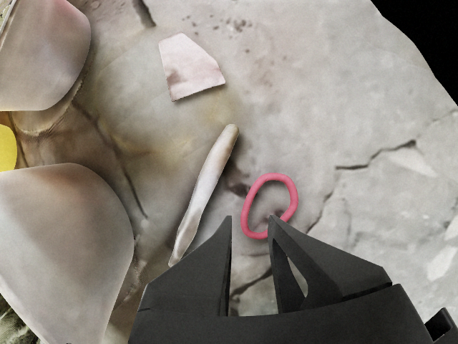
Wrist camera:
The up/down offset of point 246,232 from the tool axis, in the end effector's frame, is 1.9 centimetres down.
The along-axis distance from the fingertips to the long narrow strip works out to 0.9 centimetres.
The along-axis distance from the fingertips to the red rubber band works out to 2.1 centimetres.
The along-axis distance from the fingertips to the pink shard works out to 3.8 centimetres.
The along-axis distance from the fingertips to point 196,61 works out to 3.9 centimetres.
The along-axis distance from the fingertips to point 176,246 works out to 0.6 centimetres.
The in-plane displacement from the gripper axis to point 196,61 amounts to 3.3 centimetres to the left and 9.4 centimetres up.
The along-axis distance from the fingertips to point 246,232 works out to 1.3 centimetres.
